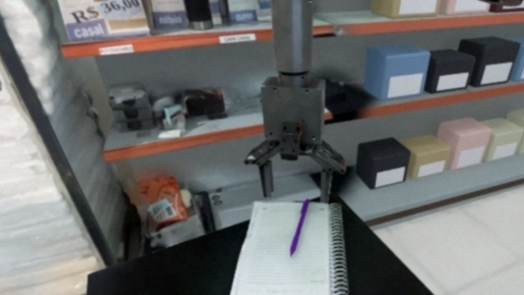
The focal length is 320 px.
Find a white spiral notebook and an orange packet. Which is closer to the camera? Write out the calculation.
White spiral notebook: pixel (253, 281), depth ~ 47.9 cm
Orange packet: pixel (162, 209), depth ~ 132.1 cm
Compare the depths: 47.9 < 132.1
Answer: white spiral notebook
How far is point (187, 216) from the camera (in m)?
1.331
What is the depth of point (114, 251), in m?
1.273
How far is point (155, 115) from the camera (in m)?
1.331
